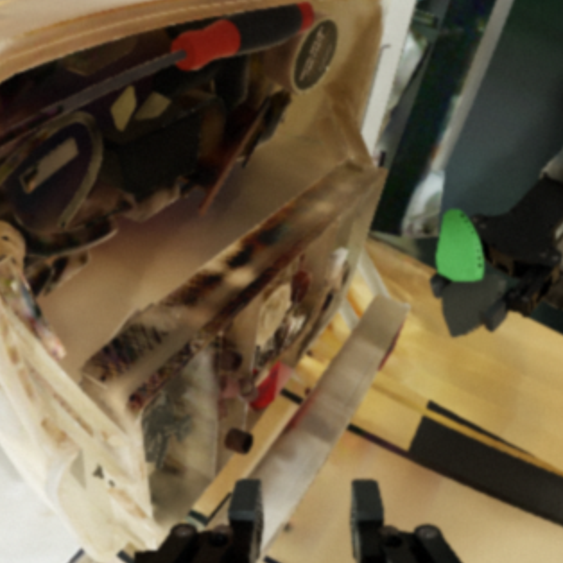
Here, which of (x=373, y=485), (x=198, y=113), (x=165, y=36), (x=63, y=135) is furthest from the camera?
(x=198, y=113)

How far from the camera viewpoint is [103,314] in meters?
0.268

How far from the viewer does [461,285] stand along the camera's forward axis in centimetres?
35.5

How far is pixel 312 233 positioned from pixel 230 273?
64 millimetres

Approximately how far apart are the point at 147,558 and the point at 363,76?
14.49 inches

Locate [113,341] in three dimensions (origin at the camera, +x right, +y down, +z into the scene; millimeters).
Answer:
(-72, 26, 202)

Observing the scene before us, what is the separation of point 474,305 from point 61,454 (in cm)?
28.9

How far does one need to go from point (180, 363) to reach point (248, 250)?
0.092 metres

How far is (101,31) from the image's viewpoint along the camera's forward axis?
0.127 meters

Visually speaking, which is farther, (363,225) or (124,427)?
(363,225)

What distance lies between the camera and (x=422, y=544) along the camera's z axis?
0.108 metres

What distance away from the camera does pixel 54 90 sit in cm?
19.8

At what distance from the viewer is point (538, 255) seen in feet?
1.100

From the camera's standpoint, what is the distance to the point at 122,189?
0.252 meters

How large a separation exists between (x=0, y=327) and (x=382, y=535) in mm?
131

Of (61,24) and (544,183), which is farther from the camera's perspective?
(544,183)

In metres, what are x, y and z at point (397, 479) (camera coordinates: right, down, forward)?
(0.164, 0.287, 0.661)

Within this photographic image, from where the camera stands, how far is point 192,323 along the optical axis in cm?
21.7

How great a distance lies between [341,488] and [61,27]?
653 millimetres

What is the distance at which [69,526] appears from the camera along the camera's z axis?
261 millimetres

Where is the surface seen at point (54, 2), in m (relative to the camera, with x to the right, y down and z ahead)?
(-0.092, -0.110, 0.161)

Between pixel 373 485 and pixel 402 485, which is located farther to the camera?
pixel 402 485

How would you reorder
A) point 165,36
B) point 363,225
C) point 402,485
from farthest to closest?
point 402,485 → point 363,225 → point 165,36
